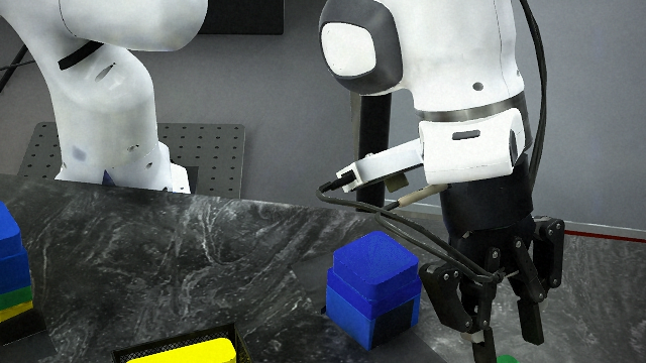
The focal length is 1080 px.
- Which is closer: the spot at [423, 257], the black mesh basket at [232, 329]?
- The black mesh basket at [232, 329].
- Any idea how far the black mesh basket at [232, 329] is from the spot at [246, 282]? Report lengths in inches. No need to be exact.
- Roughly 5 inches.
- Give an estimate of the distance between the spot at [423, 257] and the small blue block at [374, 254]. Report lengths in inches. No need to be exact.
- Roughly 5 inches.
- how far away is the green block at [4, 301] from the camera in this shot
Report lengths in inches. No need to be exact.
- Roughly 38 inches.
- How distant is the spot at [107, 343] from the green block at [4, 301]? Report lengths in inches. No need to be exact.
- Roughly 4 inches.
- How far is the spot at [246, 282] from where the picture was taken? Report lengths in inches. No need to be exact.
- Roughly 42 inches.
- Give me the range from the camera to the small blue block at [374, 254]. Report lengths in inches. No need to be exact.
- Roughly 39 inches.
- How much distance separates the camera from the spot at [362, 256]? Report lengths in inches. No need to be exact.
- Roughly 39 inches.
